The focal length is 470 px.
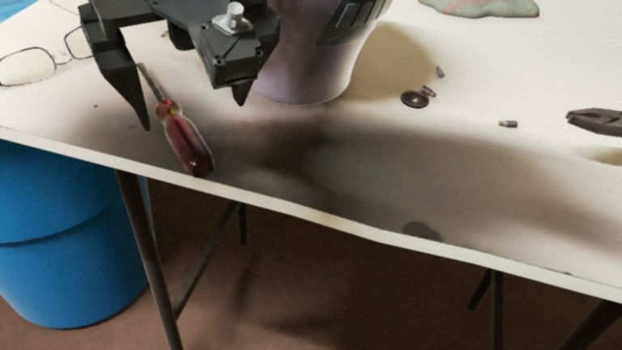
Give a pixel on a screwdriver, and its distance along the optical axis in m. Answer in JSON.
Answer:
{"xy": [195, 151], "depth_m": 0.387}

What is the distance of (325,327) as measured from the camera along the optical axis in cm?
122.2

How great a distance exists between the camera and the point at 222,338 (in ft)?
3.88

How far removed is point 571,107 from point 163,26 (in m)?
0.49

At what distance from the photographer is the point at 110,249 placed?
103.5 cm

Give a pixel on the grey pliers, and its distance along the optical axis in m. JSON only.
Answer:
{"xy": [607, 124], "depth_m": 0.416}

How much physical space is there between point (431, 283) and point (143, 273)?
0.78 m

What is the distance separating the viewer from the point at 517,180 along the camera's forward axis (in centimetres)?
43.0

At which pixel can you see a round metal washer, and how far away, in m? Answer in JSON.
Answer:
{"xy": [419, 96], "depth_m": 0.513}

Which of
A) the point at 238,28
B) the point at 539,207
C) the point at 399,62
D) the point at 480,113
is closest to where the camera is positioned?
the point at 238,28

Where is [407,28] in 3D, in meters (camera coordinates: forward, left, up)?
(0.630, -0.129, 0.195)

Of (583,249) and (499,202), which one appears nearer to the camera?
(583,249)

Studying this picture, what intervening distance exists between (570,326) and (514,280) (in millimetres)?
176

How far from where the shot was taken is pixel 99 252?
3.319 feet

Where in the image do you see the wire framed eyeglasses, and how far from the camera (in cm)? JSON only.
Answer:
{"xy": [18, 67], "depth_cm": 48.0}

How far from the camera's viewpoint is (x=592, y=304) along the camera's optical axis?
52.23 inches

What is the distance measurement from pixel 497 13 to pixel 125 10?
22.02 inches

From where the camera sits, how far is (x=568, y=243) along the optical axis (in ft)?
1.25

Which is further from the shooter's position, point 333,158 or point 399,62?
point 399,62

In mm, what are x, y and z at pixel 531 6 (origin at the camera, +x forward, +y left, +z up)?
(671, -313, 239)

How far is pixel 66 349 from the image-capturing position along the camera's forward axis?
1.14 metres
